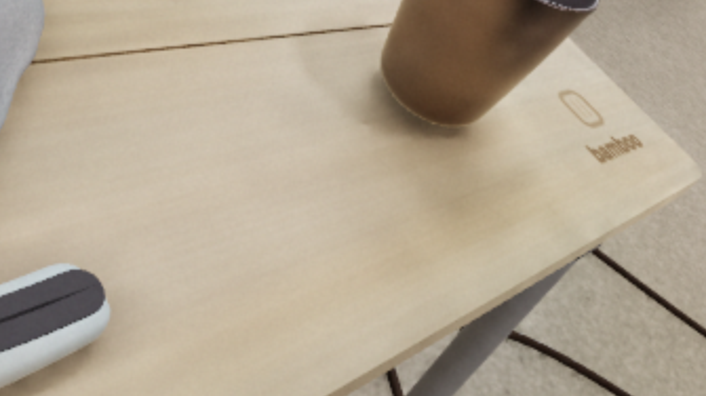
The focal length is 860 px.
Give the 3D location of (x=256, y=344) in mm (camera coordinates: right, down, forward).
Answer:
(-27, 42, 260)

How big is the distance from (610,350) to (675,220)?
39.4cm

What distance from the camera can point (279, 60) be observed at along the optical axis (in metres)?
0.360

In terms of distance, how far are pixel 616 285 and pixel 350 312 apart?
0.971 m

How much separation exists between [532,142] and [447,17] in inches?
4.04

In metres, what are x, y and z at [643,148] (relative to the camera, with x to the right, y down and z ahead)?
(0.160, -0.027, 0.464)

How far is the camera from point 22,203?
0.836ft

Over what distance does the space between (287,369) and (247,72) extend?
133 millimetres

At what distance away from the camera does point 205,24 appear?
35.3cm

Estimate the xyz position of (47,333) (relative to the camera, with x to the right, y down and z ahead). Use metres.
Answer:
(-0.073, 0.032, 0.219)

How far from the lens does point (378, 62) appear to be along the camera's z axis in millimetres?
396

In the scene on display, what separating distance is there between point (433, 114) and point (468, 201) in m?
0.041

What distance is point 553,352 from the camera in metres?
1.015

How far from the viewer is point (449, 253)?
0.328 meters

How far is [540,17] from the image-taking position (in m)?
0.322

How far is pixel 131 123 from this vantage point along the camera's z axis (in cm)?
29.6

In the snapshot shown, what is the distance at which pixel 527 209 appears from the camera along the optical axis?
1.219 feet
